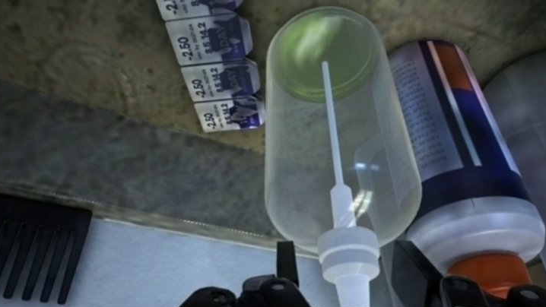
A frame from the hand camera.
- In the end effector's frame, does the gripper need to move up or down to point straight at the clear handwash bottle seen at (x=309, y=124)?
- Up
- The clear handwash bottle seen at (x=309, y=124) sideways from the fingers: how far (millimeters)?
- Left by 13 millimeters
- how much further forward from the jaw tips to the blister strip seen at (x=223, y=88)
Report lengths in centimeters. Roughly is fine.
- 11 centimeters
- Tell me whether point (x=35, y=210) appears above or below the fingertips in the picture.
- Above
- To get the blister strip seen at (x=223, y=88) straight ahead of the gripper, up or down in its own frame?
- Up
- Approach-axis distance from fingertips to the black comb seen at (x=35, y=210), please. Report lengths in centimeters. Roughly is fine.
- 7 centimeters
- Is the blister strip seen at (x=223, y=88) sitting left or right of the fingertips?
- Left
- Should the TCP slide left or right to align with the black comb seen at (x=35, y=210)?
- Left
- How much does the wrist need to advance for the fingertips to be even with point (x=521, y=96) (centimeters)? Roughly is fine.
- 9 centimeters
